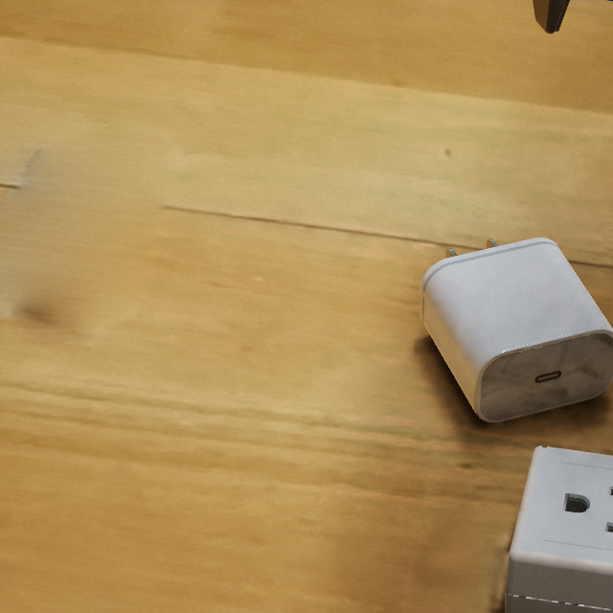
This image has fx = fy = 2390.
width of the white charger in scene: 4.4 centimeters
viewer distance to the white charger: 65.2 centimeters
